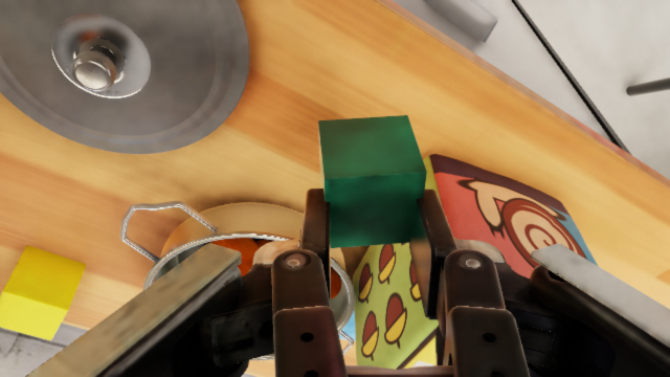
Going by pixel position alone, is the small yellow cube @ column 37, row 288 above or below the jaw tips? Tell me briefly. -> In the photo, the small yellow cube @ column 37, row 288 is below the jaw tips.
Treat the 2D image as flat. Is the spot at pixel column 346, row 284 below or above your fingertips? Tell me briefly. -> In the 2D image, the spot at pixel column 346, row 284 is below the fingertips.
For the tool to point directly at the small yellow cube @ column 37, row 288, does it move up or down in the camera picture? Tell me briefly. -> Direction: down.
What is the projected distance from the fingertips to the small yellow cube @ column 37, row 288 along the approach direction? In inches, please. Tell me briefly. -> Looks like 2.1 inches.
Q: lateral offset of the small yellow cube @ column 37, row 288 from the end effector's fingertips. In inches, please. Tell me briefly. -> Looks like 5.9 inches left.
